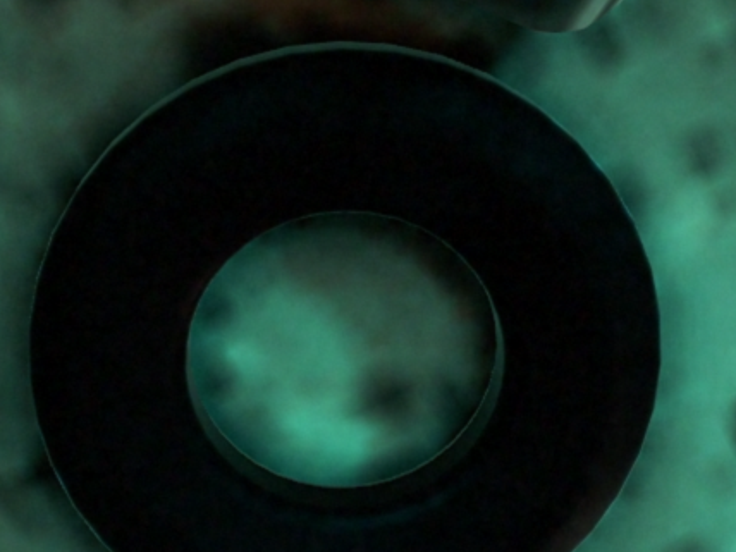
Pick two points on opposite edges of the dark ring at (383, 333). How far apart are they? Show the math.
Real size ≈ 5.8 cm
Edge pixels: (29, 333), (662, 333)
Size in pixels = 662 - 29 = 633 px
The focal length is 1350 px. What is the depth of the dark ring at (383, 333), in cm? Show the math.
Distance from the camera = focal length * real size / size in pixels = 1350 * 5.8 / 633 = 12.4 cm
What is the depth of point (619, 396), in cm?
12.5
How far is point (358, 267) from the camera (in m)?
0.13
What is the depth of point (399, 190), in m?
0.12
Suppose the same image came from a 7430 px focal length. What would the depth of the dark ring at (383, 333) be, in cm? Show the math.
Distance from the camera = focal length * real size / size in pixels = 7430 * 5.8 / 633 = 68.1 cm
